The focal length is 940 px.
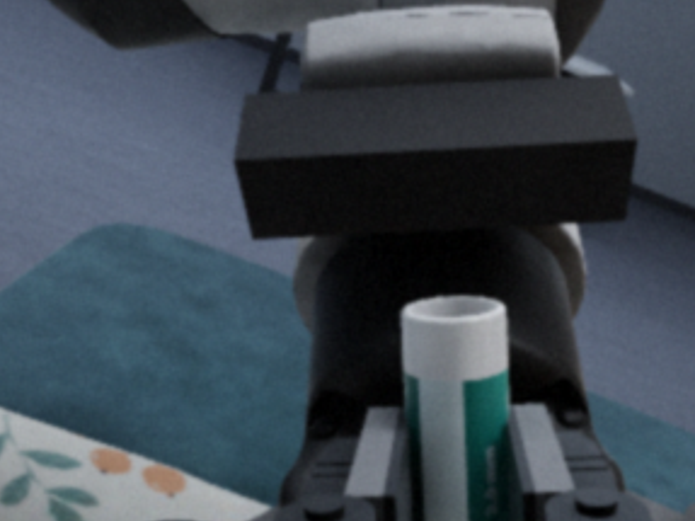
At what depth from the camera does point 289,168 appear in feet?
0.696

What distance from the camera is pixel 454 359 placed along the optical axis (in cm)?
13.7

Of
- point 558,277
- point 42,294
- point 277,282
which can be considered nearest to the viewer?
point 558,277

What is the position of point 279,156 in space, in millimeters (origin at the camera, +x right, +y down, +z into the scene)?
(-15, -23, 211)

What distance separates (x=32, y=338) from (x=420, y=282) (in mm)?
403

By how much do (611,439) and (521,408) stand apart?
621 mm

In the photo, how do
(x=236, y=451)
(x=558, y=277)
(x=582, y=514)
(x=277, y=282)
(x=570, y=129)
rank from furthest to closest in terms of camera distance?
1. (x=277, y=282)
2. (x=236, y=451)
3. (x=558, y=277)
4. (x=570, y=129)
5. (x=582, y=514)

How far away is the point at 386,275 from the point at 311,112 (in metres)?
0.047

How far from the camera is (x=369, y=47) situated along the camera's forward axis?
0.223m

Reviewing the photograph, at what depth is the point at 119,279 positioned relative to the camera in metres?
0.686

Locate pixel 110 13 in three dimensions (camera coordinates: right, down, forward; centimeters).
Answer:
(-6.8, -7.1, 27.2)

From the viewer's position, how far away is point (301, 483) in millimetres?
228

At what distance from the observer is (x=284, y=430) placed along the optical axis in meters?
0.580

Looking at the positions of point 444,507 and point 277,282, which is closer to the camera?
point 444,507

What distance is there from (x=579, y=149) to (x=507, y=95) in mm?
24

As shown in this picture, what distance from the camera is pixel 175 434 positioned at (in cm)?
53.7

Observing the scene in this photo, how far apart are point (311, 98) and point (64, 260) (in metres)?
0.499

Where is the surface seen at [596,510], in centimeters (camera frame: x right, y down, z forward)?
(2.9, 2.9, 10.6)

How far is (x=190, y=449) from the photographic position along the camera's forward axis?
530mm

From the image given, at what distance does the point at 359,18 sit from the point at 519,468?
139 mm

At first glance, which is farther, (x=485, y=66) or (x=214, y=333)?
(x=214, y=333)

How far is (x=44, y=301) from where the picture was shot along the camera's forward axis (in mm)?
621

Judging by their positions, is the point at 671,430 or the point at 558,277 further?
the point at 671,430
